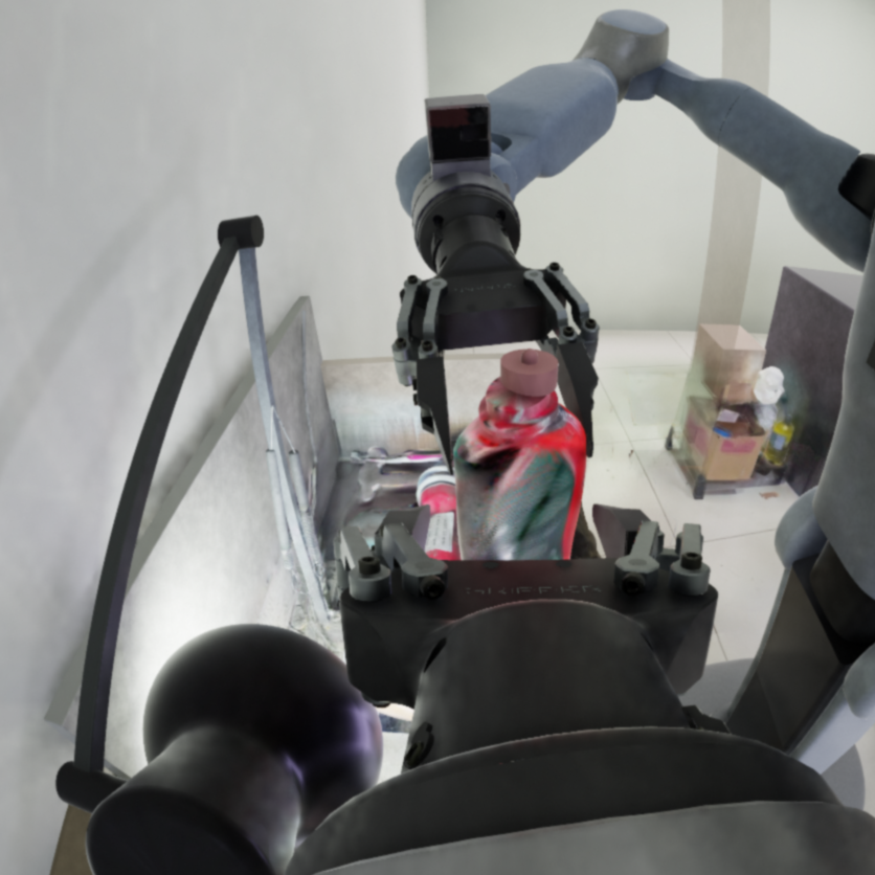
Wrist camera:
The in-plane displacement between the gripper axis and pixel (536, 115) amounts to 0.032 m right and 0.286 m up.
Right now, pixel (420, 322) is 0.110 m from the gripper tips.
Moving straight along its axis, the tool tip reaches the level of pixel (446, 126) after 0.092 m.
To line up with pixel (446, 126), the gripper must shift left.
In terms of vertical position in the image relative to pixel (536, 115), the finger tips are further down.
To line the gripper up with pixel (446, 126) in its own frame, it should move 0.038 m left and 0.223 m up.
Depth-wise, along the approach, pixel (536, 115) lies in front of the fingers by 0.198 m.
